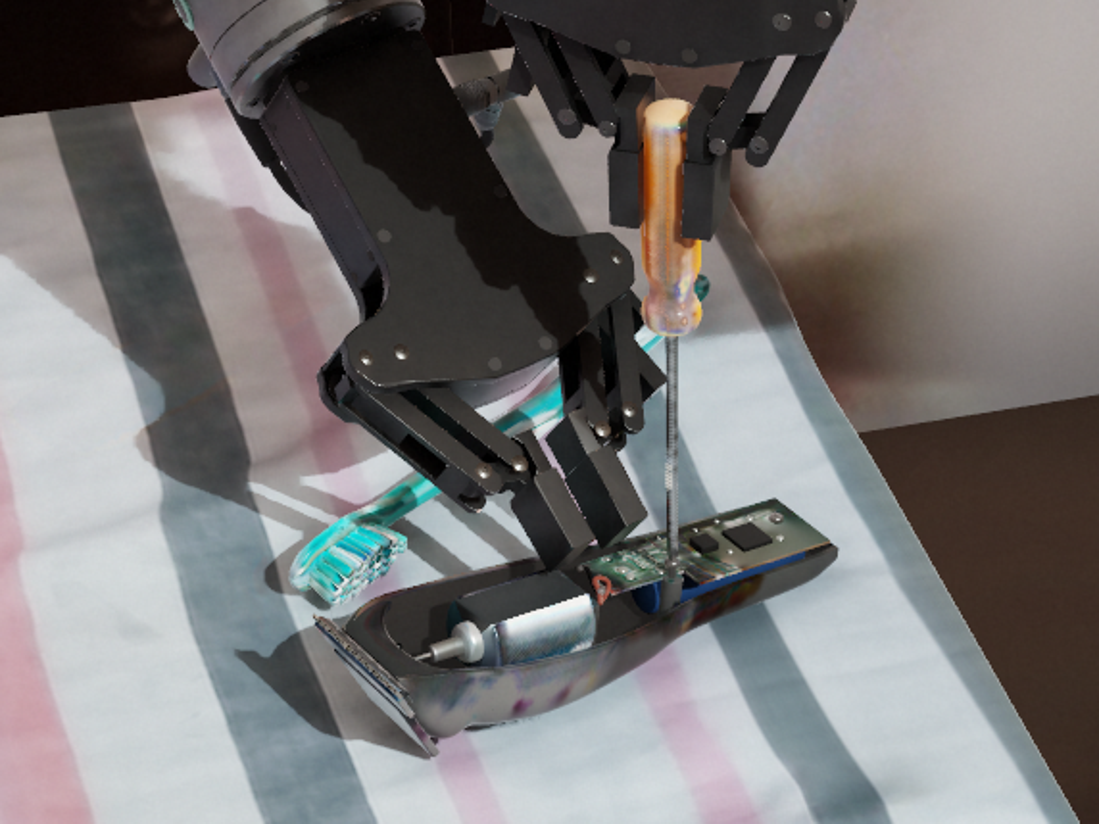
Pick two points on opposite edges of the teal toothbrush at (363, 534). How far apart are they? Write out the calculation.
True size: about 1.9 cm
Edge pixels: (348, 514), (389, 570)
Size in the image = sqrt((389 - 348)^2 + (570 - 514)^2) = 69 px
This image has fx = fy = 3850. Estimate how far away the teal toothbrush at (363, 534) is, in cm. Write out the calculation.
Distance from the camera = focal length * true size / size in the image = 3850 * 1.9 / 69 = 106.0 cm
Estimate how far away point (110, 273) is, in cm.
116.1
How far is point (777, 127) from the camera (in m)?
0.909
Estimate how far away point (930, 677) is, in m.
0.997
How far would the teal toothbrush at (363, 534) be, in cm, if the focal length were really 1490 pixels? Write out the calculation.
Distance from the camera = focal length * true size / size in the image = 1490 * 1.9 / 69 = 41.0 cm
